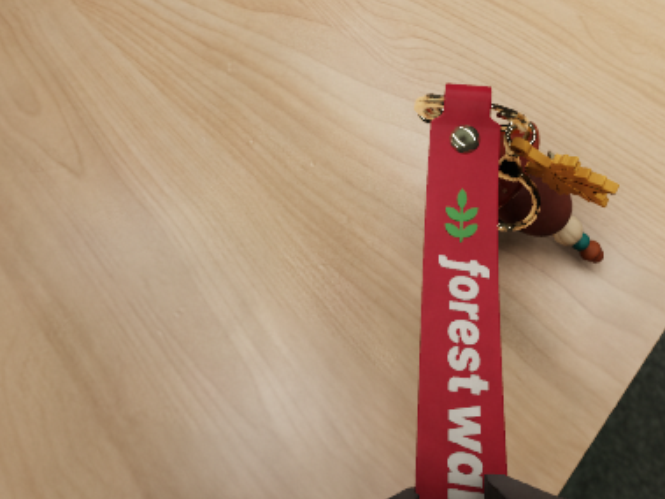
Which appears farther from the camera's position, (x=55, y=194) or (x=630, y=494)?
(x=630, y=494)

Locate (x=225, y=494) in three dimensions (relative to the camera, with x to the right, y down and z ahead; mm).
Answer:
(-27, 75, 166)

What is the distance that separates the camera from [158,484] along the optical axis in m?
0.174

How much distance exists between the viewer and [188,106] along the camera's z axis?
22.4 cm

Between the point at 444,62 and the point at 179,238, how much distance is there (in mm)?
144

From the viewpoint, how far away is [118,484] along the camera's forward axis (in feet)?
0.583

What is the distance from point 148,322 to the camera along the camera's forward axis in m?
0.193

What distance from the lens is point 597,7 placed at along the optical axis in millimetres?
179

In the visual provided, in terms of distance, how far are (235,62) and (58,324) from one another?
5.27 inches

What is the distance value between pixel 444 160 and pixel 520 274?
0.293ft

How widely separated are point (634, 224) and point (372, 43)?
6.11 inches

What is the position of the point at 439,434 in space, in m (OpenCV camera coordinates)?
(0.021, 0.032, 0.079)

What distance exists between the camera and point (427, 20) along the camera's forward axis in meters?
0.205

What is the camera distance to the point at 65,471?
0.184 metres

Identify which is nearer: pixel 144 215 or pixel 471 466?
pixel 471 466

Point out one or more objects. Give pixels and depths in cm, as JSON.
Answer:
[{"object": "red strap keychain", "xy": [481, 166], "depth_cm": 8.5}]

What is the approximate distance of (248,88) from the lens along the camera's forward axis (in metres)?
0.219
